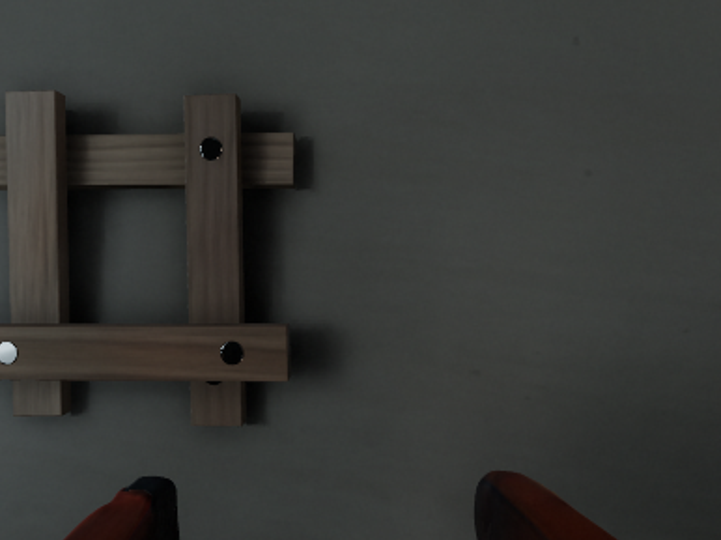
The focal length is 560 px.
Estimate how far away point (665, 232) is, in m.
0.187
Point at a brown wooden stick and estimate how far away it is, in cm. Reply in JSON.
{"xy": [127, 350], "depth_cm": 18.0}
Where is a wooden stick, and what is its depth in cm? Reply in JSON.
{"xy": [208, 206], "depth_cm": 18.3}
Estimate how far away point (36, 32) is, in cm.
20.5
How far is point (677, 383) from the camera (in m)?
0.185
